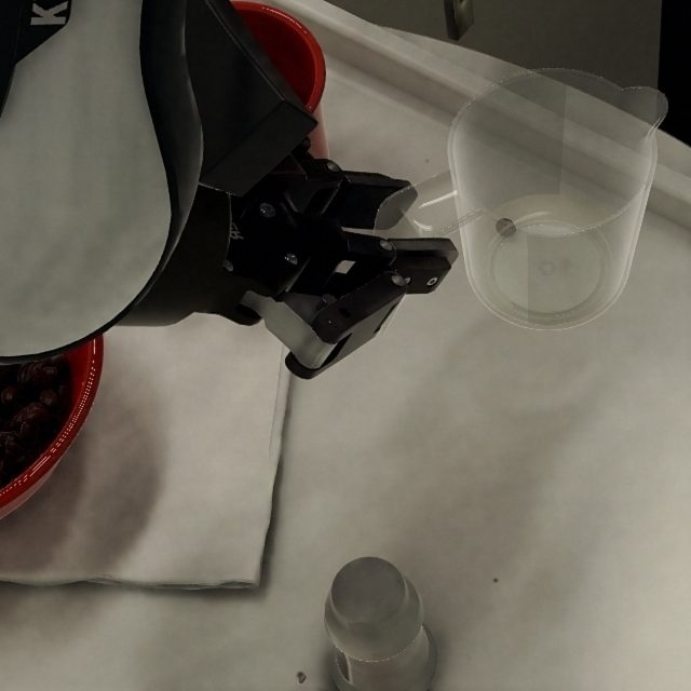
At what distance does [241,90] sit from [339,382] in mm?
312

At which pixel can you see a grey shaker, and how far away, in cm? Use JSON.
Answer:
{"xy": [366, 645], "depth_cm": 76.6}

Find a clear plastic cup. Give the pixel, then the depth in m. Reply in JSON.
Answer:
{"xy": [539, 244], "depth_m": 0.772}

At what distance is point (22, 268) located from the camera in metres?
0.476

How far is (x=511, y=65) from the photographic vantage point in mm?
985

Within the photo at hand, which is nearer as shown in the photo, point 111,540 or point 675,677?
point 675,677

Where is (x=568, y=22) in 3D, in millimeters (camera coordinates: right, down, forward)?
(215, -312, 1936)

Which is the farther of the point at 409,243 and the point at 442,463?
the point at 442,463

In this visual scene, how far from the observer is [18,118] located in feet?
1.496

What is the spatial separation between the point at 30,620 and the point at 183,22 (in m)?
0.432

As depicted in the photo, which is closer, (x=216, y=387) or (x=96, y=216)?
(x=96, y=216)

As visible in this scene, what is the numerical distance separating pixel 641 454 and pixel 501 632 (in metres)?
0.101

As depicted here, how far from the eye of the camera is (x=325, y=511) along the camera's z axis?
861 mm

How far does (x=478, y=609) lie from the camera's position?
2.718 ft

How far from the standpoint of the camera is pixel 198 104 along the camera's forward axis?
23.79 inches

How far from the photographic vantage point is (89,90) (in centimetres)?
46.2

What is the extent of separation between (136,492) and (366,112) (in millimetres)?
228

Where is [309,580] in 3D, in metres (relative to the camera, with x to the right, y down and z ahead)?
(-0.015, 0.099, 0.844)

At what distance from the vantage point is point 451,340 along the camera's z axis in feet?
2.949
